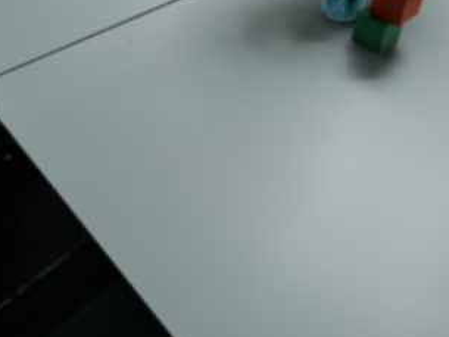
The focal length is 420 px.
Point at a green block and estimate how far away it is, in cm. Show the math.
Position in the image: (374, 36)
Edge pixels: (365, 47), (382, 19)
Size in pixels = √((382 - 365)² + (47 - 19)²) = 33 px
True size ≈ 4.9 cm
Distance = focal length · true size / size in pixels = 420 · 4.9 / 33 = 62.4 cm
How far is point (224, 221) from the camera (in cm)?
40.6
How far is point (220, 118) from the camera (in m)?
0.510
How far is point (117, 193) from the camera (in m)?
0.430
